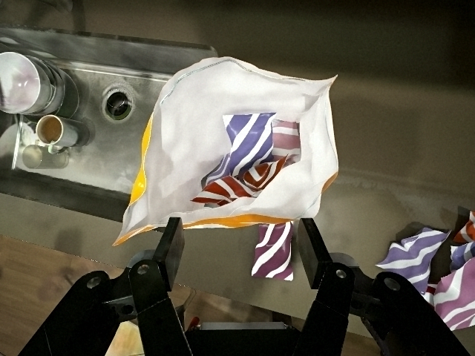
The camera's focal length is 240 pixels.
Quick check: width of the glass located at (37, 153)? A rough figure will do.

It's about 6 centimetres across.

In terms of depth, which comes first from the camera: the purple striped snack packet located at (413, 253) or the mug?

The purple striped snack packet, I think.

